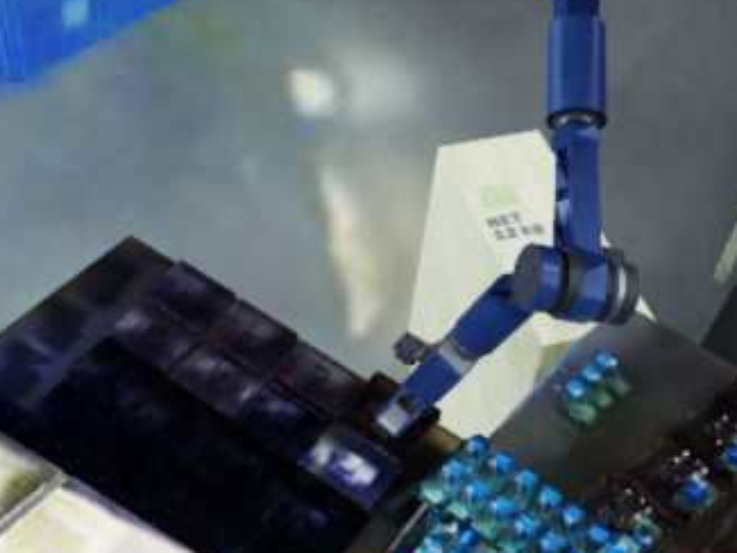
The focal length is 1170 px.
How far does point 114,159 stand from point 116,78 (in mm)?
288

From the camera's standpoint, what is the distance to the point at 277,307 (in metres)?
2.415

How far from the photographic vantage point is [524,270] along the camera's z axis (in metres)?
1.075

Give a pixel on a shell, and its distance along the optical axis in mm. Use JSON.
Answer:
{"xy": [286, 420], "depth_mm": 1328}

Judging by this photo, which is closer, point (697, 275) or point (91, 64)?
point (697, 275)

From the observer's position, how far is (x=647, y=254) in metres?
2.595

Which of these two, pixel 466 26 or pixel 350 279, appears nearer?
pixel 350 279

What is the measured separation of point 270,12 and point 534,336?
1651mm

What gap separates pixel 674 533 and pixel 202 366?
1.843 feet

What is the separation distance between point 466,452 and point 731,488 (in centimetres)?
31.5

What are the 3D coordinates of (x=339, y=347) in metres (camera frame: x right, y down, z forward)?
(-0.059, 0.143, 2.359)

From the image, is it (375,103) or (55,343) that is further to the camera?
(375,103)

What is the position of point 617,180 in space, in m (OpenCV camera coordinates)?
(0.588, -0.227, 2.748)

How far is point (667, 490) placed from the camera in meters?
1.293

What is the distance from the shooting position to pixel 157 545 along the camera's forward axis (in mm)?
1100

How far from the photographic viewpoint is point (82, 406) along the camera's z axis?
131.9 centimetres

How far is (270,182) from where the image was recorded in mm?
2651

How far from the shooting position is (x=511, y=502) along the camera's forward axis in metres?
1.161
